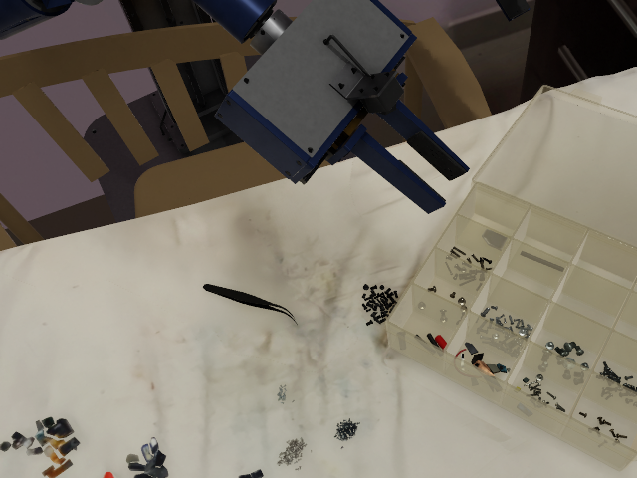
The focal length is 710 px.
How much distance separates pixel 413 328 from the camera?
27.73 inches

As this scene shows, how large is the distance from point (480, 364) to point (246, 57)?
110.8cm

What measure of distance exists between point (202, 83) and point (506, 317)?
3.091ft

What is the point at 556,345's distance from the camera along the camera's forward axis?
677 millimetres

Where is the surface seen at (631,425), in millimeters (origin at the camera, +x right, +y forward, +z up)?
(278, 628, -166)

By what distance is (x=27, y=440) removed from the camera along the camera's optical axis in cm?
69.4

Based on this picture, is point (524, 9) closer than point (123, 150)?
Yes

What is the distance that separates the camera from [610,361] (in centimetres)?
66.1

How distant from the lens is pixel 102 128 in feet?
5.01

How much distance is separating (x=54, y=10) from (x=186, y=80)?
837mm

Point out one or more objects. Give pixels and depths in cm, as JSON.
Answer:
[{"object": "black tweezers", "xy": [240, 295], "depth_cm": 74.4}, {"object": "small black component", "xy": [65, 432], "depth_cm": 69.2}, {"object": "plastic organizer box", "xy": [574, 164], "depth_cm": 76.5}]

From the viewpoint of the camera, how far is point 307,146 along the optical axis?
525mm

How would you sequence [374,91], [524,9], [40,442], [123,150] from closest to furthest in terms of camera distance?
1. [374,91]
2. [40,442]
3. [524,9]
4. [123,150]

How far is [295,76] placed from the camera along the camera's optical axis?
0.53 metres

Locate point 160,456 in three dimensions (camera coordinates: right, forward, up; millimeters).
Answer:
(-149, 667, -205)

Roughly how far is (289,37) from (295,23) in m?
0.01

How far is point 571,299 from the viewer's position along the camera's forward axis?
27.55 inches
